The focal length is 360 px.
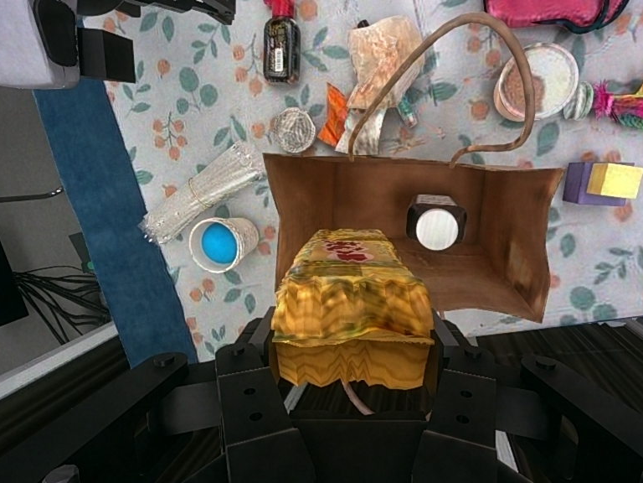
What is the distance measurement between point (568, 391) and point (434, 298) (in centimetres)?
19.9

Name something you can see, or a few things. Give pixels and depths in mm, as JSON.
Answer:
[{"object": "gold snack package", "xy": [374, 315], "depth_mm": 123}, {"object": "dark bottle", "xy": [280, 62], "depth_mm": 476}, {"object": "white cup", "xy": [244, 228], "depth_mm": 521}]

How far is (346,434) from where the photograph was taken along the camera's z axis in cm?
7.4

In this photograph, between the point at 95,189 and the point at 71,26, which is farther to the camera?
the point at 95,189

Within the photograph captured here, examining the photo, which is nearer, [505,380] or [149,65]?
[505,380]

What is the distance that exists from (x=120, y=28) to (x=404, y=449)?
68.0cm

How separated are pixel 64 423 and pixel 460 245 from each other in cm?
46.9

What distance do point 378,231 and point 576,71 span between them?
11.68 inches

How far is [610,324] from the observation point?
988mm

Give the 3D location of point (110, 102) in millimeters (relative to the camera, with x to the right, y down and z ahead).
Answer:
(-325, -216, 584)

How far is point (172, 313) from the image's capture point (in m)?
0.636

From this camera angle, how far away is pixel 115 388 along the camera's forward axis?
9.1 centimetres

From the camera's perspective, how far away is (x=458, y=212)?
36.0 cm

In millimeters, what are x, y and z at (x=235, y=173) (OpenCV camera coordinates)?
(-119, -95, 518)

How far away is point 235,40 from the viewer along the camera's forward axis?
0.516 m

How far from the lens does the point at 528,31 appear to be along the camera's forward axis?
1.383 feet

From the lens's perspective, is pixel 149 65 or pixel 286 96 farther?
pixel 149 65

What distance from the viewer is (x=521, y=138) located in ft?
0.462
